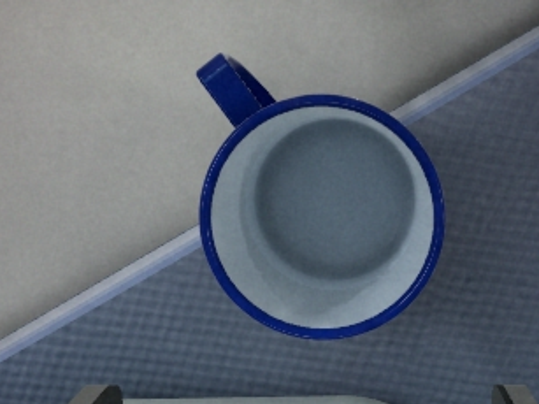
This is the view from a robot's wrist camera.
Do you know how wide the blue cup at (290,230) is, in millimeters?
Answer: 71 mm.
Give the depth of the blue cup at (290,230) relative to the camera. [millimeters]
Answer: 294 mm.
